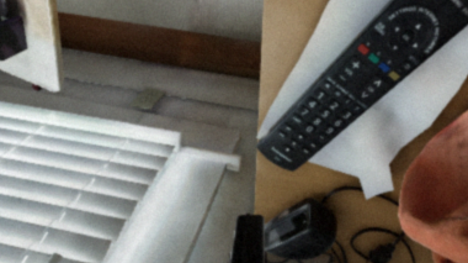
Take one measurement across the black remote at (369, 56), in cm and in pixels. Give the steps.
Physical size ≈ 4.9 cm
Edge pixels: (352, 39), (397, 84)
Size in the image = √((397 − 352)² + (84 − 39)²) = 64 px
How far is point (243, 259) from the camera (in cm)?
8.8
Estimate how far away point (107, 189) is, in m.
0.58
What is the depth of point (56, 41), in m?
0.33
